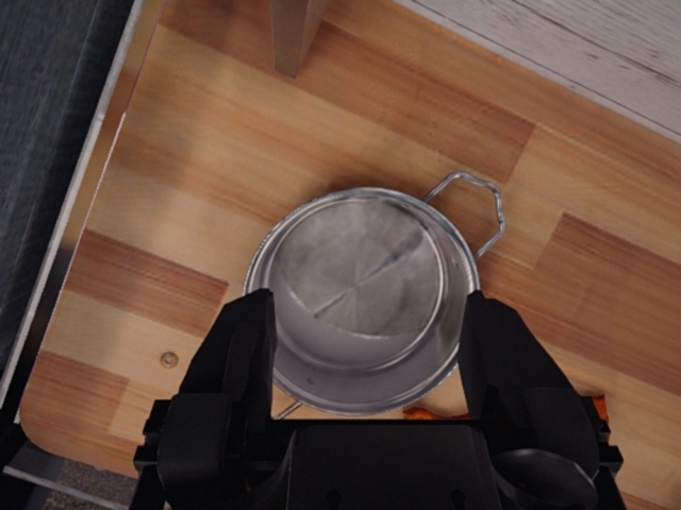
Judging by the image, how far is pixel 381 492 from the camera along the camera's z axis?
0.07 meters

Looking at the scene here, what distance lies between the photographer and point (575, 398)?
0.12 metres

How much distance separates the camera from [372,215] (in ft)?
0.83

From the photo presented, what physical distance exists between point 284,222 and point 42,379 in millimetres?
137

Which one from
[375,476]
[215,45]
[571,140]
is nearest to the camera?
[375,476]

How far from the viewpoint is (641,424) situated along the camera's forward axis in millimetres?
294

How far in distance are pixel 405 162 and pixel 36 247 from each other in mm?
190

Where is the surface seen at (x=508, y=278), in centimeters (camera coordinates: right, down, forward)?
(7.8, 1.1, 26.8)

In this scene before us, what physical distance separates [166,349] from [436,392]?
130 millimetres

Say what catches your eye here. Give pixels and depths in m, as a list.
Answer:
- silver metal pot (359, 338): 0.267 m

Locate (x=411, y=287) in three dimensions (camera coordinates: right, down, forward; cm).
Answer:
(3.3, 1.5, 26.4)

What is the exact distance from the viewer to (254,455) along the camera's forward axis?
0.12 m

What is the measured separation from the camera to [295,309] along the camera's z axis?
261mm

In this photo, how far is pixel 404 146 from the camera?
0.816 feet

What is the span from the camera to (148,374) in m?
0.26

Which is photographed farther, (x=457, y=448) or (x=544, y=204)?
(x=544, y=204)

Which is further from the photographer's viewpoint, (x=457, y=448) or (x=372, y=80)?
(x=372, y=80)

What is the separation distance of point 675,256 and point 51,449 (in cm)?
30.8
